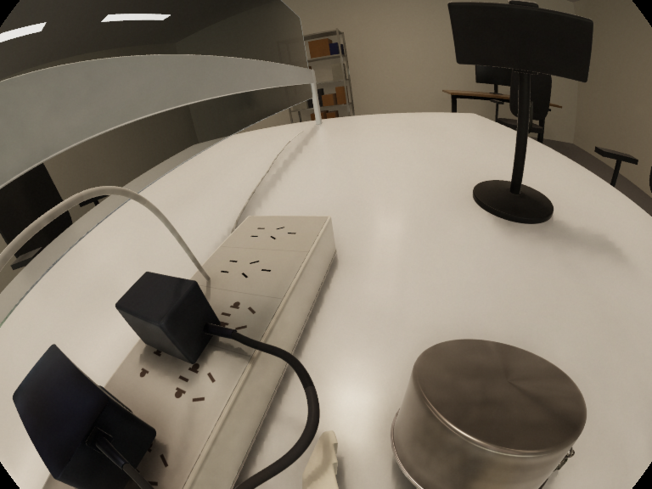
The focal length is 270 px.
Question: Am I, at my fingertips, closer than 0.25 metres to the black plug at (x=156, y=310)? Return a boolean.
Answer: true

